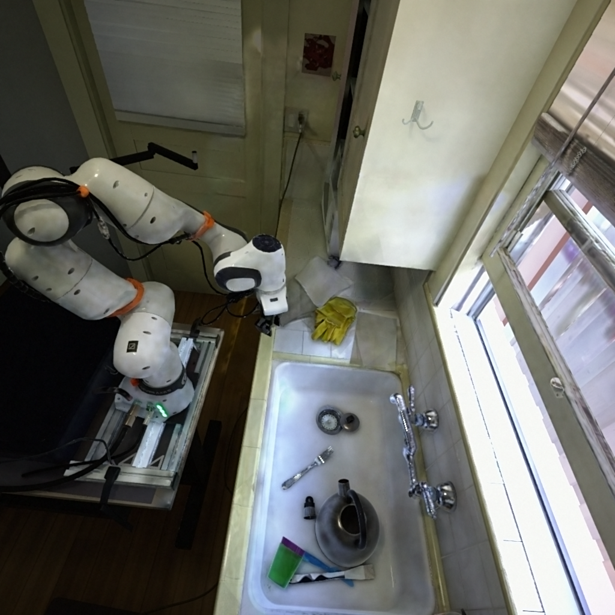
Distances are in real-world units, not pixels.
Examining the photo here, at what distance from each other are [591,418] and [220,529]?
5.428ft

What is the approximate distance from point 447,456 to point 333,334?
1.892 ft

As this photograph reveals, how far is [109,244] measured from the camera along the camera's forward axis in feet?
7.570

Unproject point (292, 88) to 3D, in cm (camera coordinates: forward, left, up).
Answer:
(158.7, 6.7, 99.6)

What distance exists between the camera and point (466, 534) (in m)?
0.812

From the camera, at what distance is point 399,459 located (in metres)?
1.166

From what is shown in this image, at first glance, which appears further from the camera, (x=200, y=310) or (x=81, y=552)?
(x=200, y=310)

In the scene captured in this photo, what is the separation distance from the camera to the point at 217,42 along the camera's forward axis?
58.44 inches

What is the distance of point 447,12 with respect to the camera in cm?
67.3

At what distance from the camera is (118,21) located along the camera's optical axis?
4.746 ft

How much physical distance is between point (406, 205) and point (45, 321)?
1116 millimetres

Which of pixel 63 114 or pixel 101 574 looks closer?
pixel 101 574

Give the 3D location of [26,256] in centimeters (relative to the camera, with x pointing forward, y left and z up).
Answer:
(60.3, 48.7, 8.8)

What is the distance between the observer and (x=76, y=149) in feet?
6.051

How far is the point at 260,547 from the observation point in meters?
0.970

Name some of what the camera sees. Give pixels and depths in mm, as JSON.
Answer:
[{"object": "light grey sheet", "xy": [320, 282], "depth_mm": 1531}, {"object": "steel kettle", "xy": [346, 523], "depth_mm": 1098}, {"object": "cabinet door", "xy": [380, 36], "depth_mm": 874}, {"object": "yellow gloves", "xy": [331, 328], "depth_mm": 1341}]

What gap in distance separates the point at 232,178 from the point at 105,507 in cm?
165.8

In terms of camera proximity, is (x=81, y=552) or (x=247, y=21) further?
(x=81, y=552)
